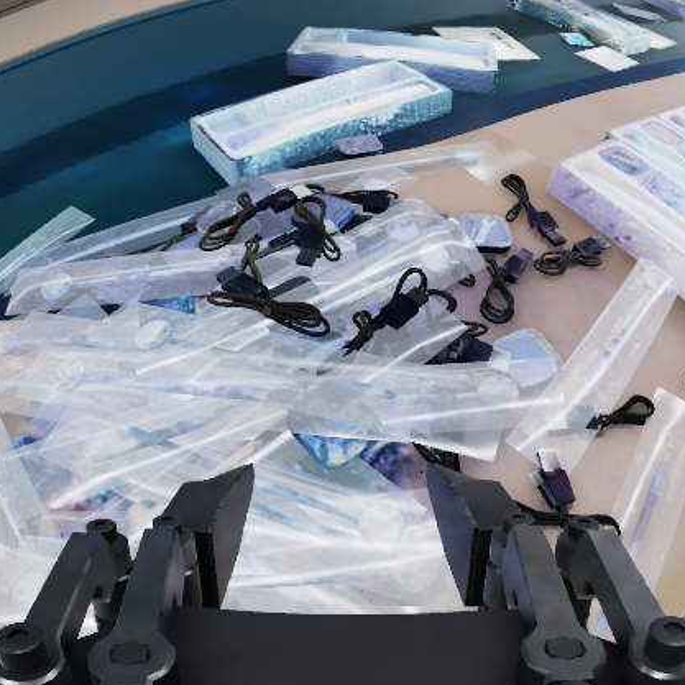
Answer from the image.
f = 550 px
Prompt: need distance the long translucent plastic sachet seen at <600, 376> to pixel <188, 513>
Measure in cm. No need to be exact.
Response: About 29 centimetres

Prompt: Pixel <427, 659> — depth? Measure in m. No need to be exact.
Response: About 0.06 metres

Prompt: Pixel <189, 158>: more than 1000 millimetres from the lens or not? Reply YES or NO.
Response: NO

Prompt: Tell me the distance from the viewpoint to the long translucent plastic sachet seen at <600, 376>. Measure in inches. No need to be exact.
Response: About 13 inches

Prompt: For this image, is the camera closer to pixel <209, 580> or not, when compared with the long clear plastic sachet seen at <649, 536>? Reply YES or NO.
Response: YES

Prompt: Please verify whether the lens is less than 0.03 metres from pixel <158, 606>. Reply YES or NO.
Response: NO

